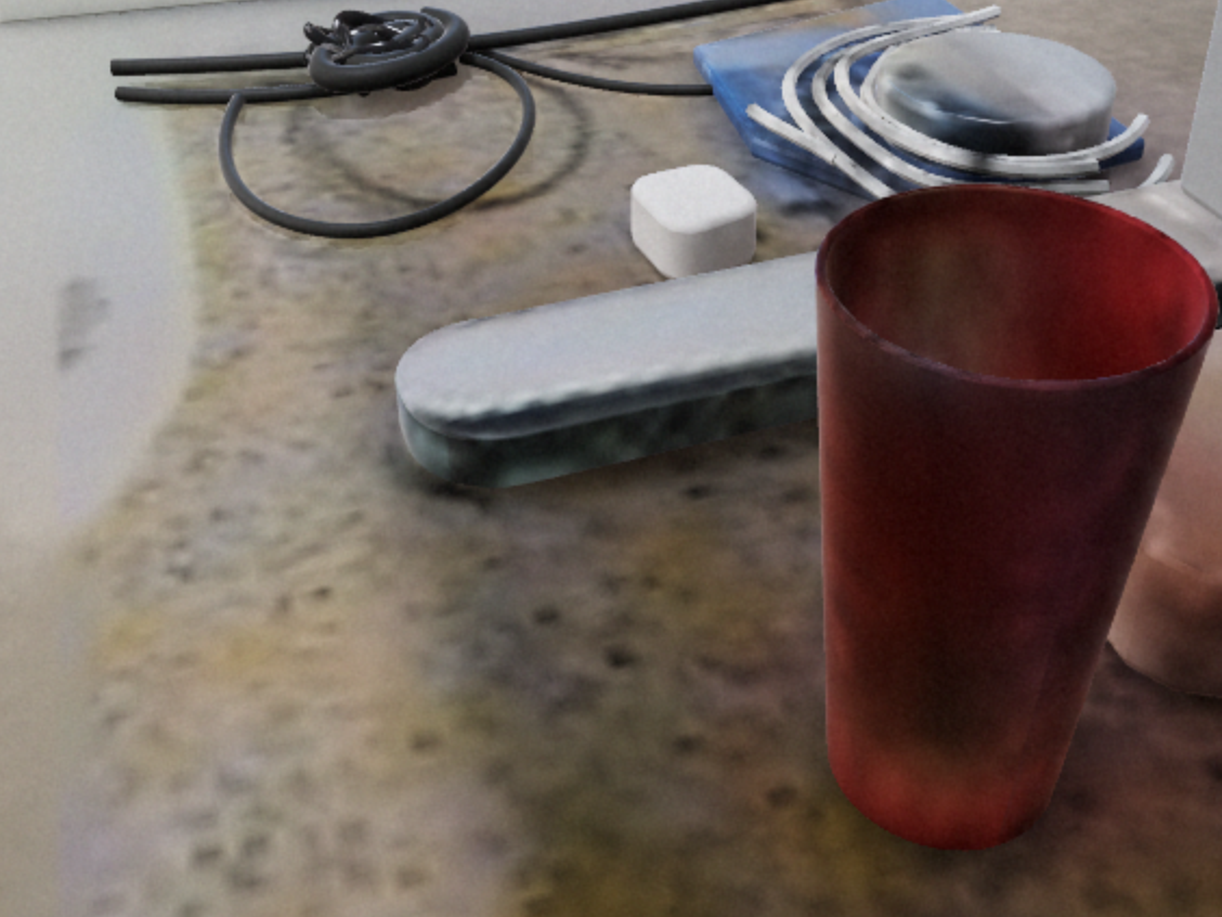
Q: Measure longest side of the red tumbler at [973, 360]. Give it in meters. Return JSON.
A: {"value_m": 0.159}
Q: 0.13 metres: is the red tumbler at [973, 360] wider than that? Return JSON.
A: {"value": false}
